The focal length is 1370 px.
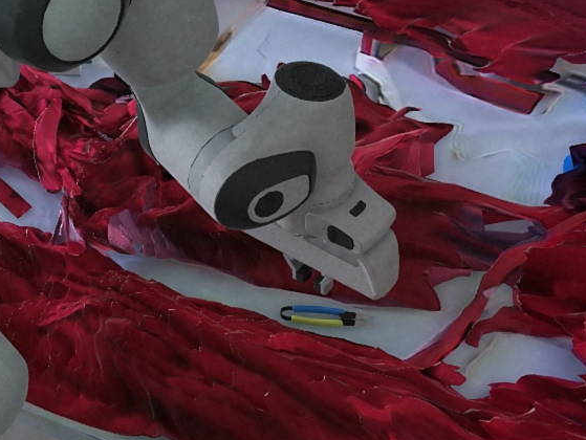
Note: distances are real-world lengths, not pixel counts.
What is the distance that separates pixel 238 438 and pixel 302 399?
0.079 m

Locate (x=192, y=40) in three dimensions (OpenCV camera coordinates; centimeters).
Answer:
(-8.2, -14.6, 111.5)

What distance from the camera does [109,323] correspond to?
1497mm

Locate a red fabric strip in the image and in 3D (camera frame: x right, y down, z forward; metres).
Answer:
[18, 206], at (-0.344, -0.016, 1.719)

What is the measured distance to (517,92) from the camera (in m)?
1.844

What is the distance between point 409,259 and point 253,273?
7.30 inches

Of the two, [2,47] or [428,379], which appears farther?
[428,379]

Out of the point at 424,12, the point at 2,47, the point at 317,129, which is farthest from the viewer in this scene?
the point at 424,12

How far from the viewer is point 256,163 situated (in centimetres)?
128.5

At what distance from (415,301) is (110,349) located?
0.358 meters

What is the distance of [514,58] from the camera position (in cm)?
187.7

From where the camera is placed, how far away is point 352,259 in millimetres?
1427

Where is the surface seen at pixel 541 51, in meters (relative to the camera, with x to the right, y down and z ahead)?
(0.342, -0.232, 1.889)

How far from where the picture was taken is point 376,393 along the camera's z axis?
1.430 metres

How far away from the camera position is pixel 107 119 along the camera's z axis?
68.74 inches

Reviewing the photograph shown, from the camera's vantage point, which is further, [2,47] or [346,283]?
[346,283]

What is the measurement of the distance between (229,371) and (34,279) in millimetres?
276

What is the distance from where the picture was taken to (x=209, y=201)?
4.271 feet
